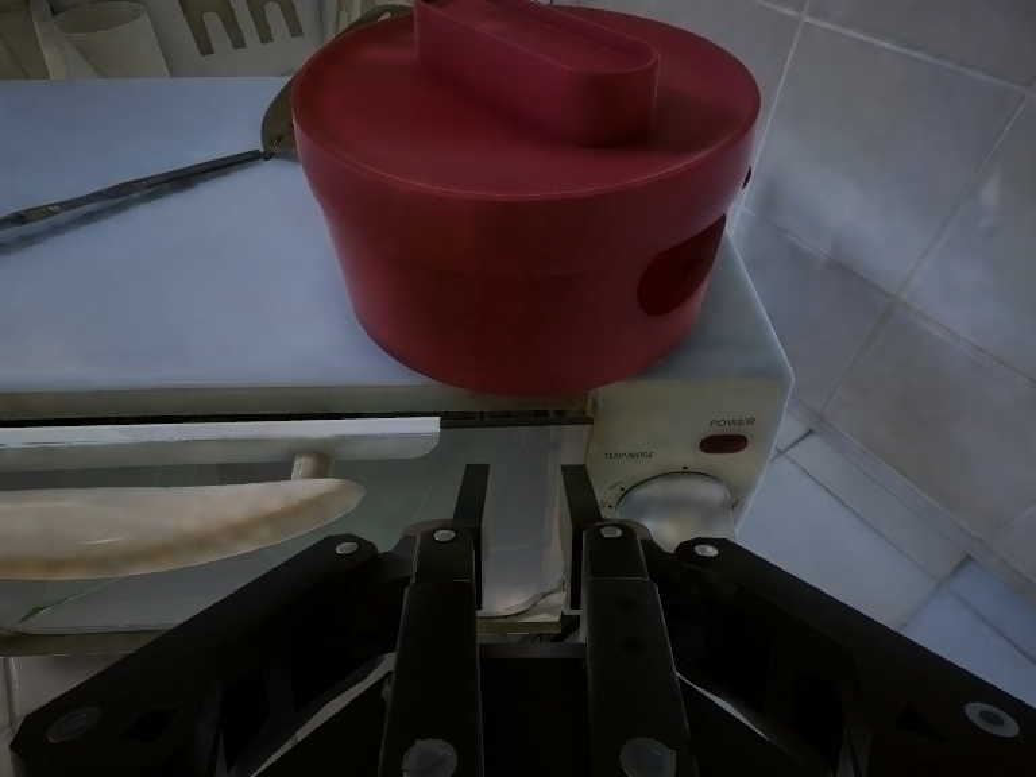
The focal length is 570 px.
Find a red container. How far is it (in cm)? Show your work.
Location: (440, 158)
Edge pixels: (303, 171), (725, 224)
Size in pixels = √((725 − 303)² + (224 − 171)²) = 425 px
True size ≈ 10.0 cm
Depth = focal length × true size ÷ size in pixels = 570 × 10.0 ÷ 425 = 13.4 cm
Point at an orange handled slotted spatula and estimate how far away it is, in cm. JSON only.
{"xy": [277, 128], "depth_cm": 24.6}
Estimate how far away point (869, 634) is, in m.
0.089
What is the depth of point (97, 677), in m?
0.081
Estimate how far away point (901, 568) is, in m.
0.335
